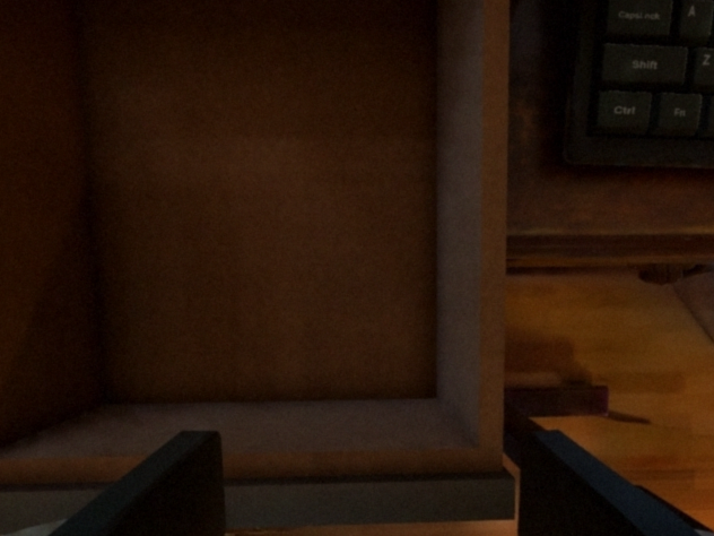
Operator: How far from the camera would you say the point at (419, 478) is?
[1] 12.3 centimeters
[2] 7.8 centimeters
Robot: 1
Operator: How far away from the viewer does the point at (60, 451) sit?
[1] 34.9 centimeters
[2] 13.3 centimeters
[3] 21.6 centimeters
[4] 8.2 centimeters
Robot: 2
Operator: Report the depth value at the point at (478, 127).
[1] 7.5 centimeters
[2] 14.0 centimeters
Robot: 2
Operator: How much distance separates the camera from the point at (445, 134)?
[1] 32.9 centimeters
[2] 57.8 centimeters
[3] 10.7 centimeters
[4] 18.7 centimeters
Robot: 4
